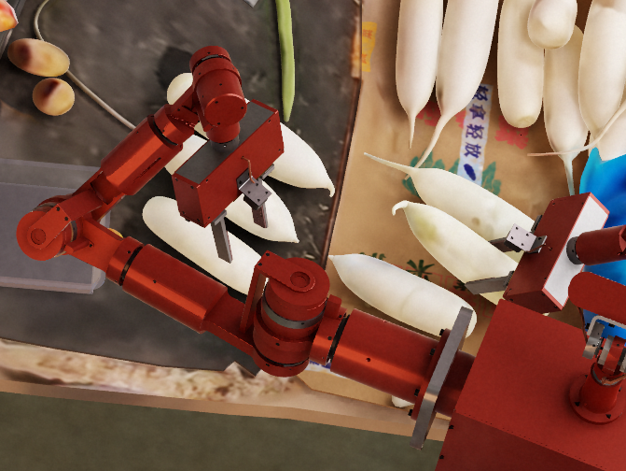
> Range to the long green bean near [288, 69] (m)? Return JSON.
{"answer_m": 4.68}
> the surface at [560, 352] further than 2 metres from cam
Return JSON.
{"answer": true}
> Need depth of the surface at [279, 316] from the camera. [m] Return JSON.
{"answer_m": 4.09}
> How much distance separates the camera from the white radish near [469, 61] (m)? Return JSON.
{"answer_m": 4.65}
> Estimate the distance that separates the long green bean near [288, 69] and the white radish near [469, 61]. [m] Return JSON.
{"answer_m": 0.25}
